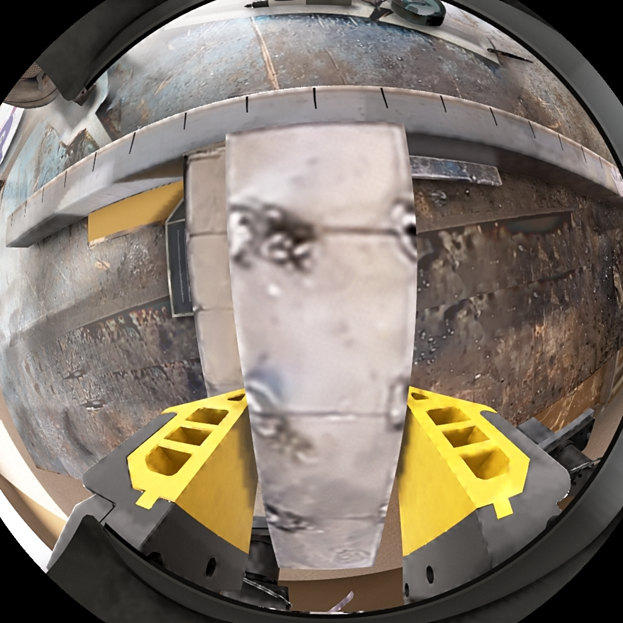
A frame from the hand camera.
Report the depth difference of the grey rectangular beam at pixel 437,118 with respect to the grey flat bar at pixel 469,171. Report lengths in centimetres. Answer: -4.1
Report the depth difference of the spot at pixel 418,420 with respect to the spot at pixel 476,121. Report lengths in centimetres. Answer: -7.9
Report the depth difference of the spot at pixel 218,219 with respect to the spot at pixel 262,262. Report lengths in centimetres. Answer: 8.7
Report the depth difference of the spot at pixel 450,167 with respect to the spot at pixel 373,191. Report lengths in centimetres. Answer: 12.6
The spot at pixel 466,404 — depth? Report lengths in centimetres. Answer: 6.6
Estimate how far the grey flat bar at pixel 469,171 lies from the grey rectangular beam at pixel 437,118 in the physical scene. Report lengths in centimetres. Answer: 6.7
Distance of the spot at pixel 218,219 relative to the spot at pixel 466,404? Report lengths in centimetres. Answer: 16.1
